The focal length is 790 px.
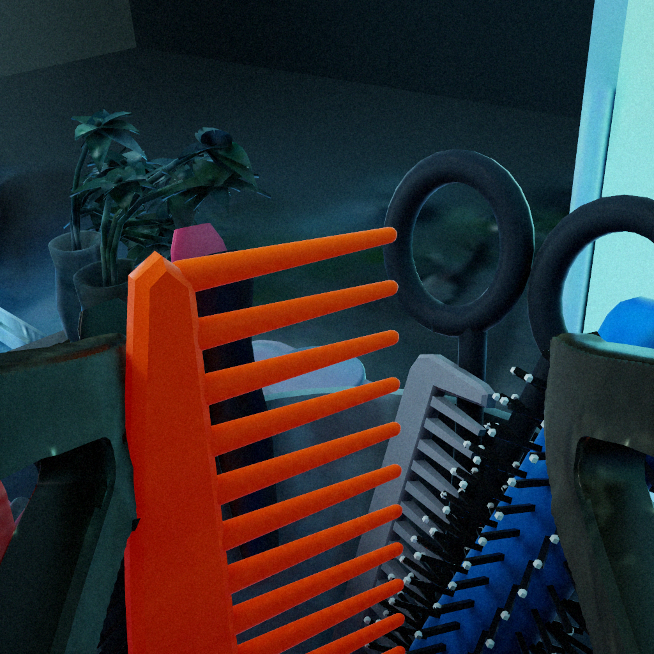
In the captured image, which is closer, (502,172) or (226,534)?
(226,534)

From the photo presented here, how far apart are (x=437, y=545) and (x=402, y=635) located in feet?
0.094

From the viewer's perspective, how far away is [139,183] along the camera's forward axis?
87.2 centimetres

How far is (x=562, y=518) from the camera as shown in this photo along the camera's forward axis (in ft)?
0.268

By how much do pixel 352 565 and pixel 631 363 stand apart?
0.057 metres

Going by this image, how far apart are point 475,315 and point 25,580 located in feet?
0.298

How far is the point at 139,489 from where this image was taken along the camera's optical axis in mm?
85

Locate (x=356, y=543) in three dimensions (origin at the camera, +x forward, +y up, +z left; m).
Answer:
(0.176, -0.049, -0.007)

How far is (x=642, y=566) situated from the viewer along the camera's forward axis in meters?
0.072

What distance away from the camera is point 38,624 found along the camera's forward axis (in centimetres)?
6.8

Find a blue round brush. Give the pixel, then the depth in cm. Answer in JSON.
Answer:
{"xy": [490, 612], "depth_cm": 12.4}

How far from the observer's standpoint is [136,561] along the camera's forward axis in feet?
0.288

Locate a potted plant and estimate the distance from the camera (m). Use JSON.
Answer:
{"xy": [224, 152], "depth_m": 0.835}

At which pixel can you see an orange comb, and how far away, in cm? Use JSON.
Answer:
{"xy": [186, 618], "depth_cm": 9.4}

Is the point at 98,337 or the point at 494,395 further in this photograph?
the point at 494,395

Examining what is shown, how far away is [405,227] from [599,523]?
0.080 m

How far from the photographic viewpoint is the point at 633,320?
10.9cm

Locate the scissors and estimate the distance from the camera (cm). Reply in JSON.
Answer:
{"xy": [552, 281], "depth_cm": 13.0}

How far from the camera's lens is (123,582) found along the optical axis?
0.428ft

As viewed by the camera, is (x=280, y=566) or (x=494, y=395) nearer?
(x=280, y=566)

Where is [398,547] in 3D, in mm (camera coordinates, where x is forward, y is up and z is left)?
(112, -31, -10)
